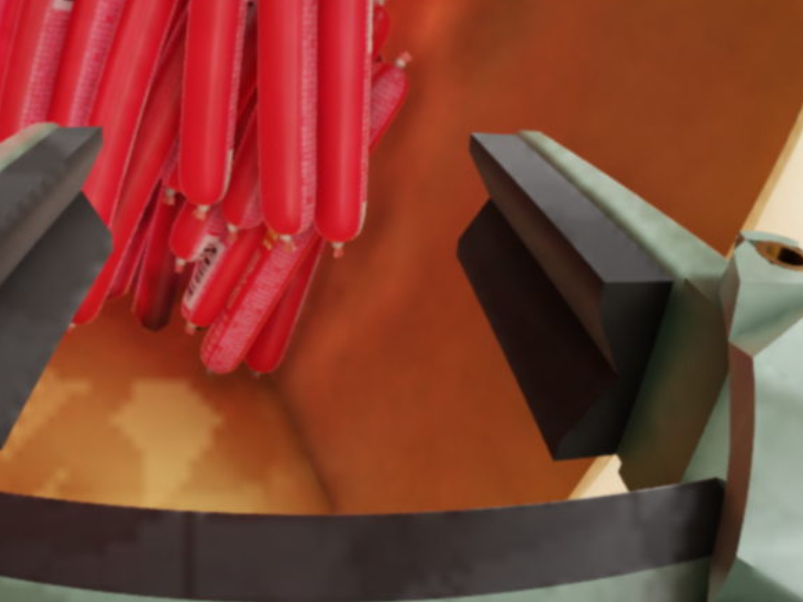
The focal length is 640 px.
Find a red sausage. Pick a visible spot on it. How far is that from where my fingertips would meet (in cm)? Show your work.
Where the fingertips would meet: pixel (285, 180), depth ≈ 10.5 cm
Red sausage: pixel (277, 155), depth ≈ 19.1 cm
Forward = object depth − fingertip depth = 19.1 − 10.5 = 8.6 cm
Right of the fingertips ≈ -0.8 cm
Down from the fingertips ≈ -1.4 cm
Total distance = √(forward² + right² + down²) = √(8.6² + (-0.8)² + (-1.4)²) = 8.7 cm
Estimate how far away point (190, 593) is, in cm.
2.3
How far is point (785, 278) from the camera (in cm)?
4.0
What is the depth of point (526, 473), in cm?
13.9
